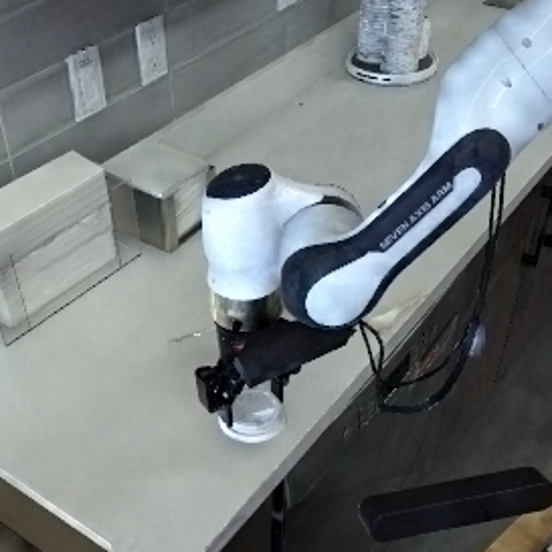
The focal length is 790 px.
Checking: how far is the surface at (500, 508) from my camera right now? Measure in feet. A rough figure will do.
2 feet
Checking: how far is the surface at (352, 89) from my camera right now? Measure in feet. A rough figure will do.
6 feet
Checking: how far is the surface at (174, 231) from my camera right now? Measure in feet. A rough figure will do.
5 feet
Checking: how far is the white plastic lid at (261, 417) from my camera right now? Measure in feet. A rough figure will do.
3 feet
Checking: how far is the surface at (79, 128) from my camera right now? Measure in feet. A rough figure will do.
4 feet
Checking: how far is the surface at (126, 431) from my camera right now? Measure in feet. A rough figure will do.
4 feet
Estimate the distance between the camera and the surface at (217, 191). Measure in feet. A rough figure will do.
3 feet
